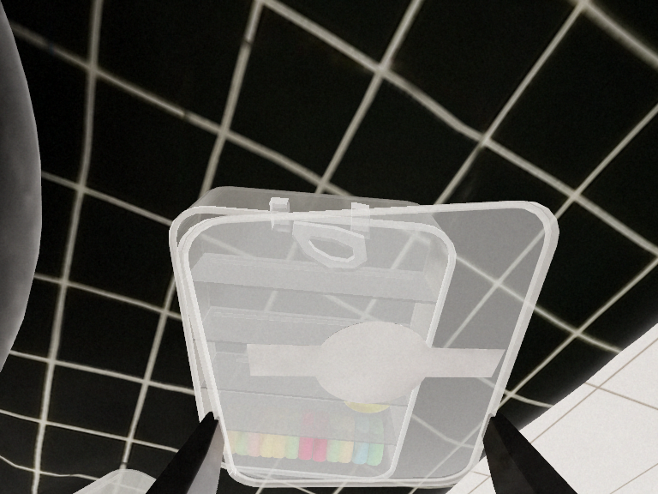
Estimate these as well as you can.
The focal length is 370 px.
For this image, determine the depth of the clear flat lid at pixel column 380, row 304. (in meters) 0.089 m
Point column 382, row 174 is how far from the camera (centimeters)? 11.1 cm
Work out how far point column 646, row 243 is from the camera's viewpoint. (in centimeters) 11.1 cm
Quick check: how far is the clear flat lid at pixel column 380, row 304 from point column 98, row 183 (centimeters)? 9.0 cm
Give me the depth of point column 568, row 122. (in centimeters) 9.9 cm
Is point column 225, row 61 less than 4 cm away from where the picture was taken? No
